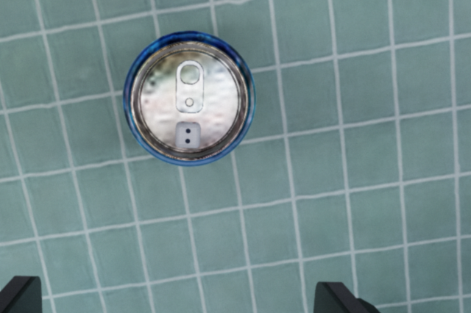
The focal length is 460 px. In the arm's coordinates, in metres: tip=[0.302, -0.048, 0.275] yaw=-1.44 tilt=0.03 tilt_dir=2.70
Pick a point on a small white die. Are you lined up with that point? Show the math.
Small white die: at (186, 131)
Spot straight below the gripper: (182, 182)
Offset right in the picture ≈ 0.001 m
Offset up in the picture ≈ 0.048 m
Picture right, in the arm's axes = (cos(yaw), sin(yaw)) = (cos(-1.44), sin(-1.44)) = (0.130, -0.991)
Picture up, in the arm's axes = (-sin(yaw), cos(yaw)) = (0.991, 0.130)
Move = offset right · picture right + offset up · picture up = 0.001 · (0.130, -0.991) + 0.048 · (0.991, 0.130) = (0.048, 0.005) m
New position = tip + move = (0.302, -0.048) + (0.048, 0.005) = (0.350, -0.043) m
Distance to move = √(0.048² + 0.005²) = 0.048 m
Lined up (within 0.02 m)? 0.048 ≥ 0.02, so no
